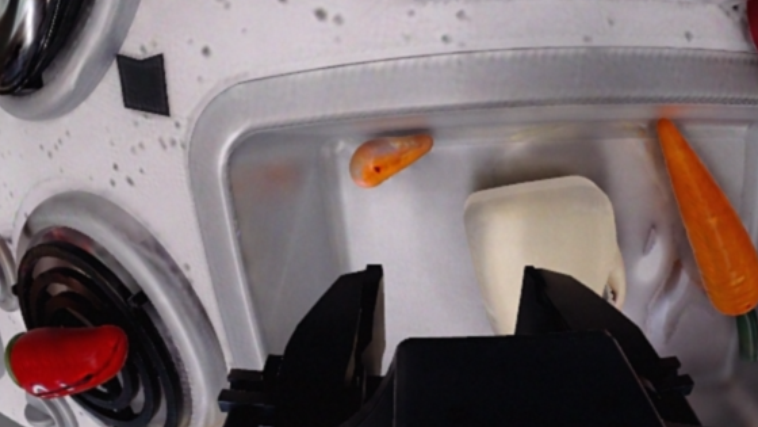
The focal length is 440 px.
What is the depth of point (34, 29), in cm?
11.0
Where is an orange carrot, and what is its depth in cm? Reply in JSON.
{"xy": [720, 269], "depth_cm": 15.2}
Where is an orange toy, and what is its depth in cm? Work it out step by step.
Location: (381, 166)
Opposite edges: (351, 177), (414, 135)
Span in the image = sqrt((414 - 351)**2 + (177 - 135)**2) = 76 px
True span ~ 3.1 cm
Distance = focal length * true span / span in the image = 440 * 3.1 / 76 = 17.9 cm
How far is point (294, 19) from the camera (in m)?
0.119
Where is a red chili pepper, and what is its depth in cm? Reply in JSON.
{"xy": [62, 353], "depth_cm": 12.4}
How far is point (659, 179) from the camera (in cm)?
17.3
